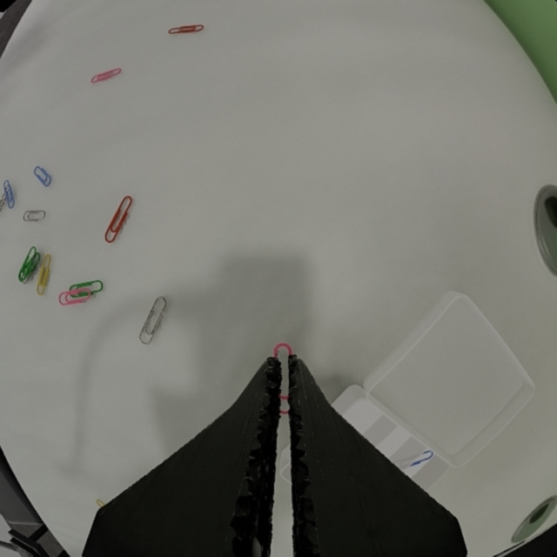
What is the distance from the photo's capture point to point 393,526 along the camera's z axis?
23mm

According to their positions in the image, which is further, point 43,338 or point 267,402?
point 43,338

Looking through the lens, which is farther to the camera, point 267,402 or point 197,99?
point 197,99

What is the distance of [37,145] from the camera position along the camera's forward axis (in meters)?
0.138

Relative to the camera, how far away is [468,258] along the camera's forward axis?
0.126m

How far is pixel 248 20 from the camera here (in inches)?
5.27

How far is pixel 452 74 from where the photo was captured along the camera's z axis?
128 mm

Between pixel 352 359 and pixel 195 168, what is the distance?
12.5 centimetres

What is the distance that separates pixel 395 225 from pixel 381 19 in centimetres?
16.5

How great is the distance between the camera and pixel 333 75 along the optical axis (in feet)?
0.429

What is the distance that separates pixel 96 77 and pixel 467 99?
0.265 metres

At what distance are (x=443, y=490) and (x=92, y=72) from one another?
392mm

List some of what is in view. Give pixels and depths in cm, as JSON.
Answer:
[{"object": "clear compartment box", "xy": [464, 360], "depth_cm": 10.7}]

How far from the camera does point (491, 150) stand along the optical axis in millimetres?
127

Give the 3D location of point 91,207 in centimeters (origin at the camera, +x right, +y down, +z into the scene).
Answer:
(-11.0, -4.2, 13.4)

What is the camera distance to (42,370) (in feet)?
0.440

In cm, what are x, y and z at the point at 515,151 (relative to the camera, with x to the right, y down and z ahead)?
(16.1, -8.6, 12.6)
